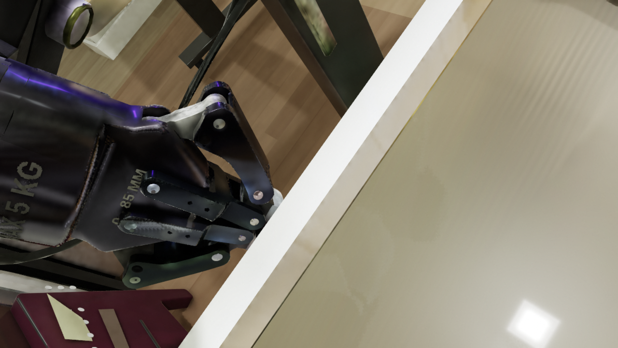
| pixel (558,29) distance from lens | 147 mm |
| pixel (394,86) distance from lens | 218 mm |
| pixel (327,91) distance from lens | 646 mm |
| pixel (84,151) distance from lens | 177 mm |
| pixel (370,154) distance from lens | 222 mm |
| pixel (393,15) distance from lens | 1401 mm |
